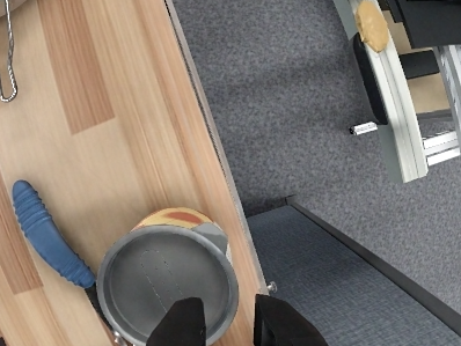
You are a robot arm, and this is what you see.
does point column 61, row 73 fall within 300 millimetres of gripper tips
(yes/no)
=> yes
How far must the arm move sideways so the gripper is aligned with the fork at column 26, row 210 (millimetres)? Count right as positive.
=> -123
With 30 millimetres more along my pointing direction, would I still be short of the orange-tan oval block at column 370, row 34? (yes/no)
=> yes
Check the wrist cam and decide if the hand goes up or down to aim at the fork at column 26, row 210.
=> up
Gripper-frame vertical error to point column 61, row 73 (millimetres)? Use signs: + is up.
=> 121
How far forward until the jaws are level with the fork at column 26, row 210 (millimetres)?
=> 57
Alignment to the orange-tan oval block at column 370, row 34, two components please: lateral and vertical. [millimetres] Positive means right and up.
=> [88, 145]
